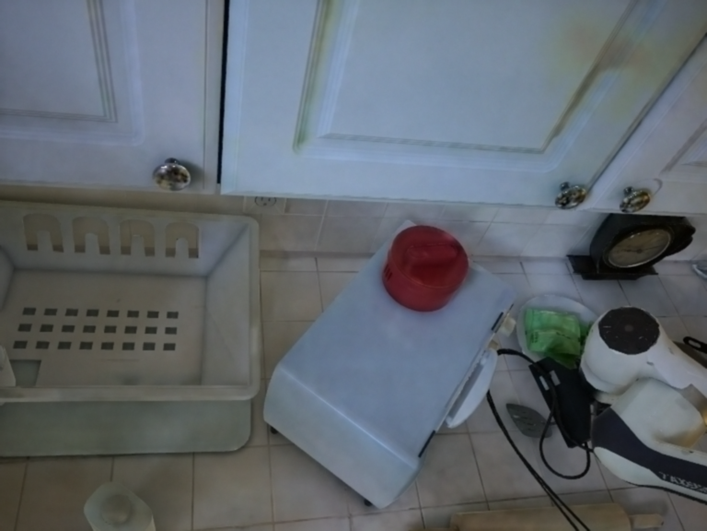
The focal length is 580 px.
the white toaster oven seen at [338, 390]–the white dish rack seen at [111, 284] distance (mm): 469
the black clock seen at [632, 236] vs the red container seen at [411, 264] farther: black clock
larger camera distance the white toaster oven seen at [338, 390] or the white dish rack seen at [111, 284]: white dish rack
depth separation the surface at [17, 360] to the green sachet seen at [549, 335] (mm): 194
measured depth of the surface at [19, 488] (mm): 787
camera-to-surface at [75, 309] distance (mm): 942
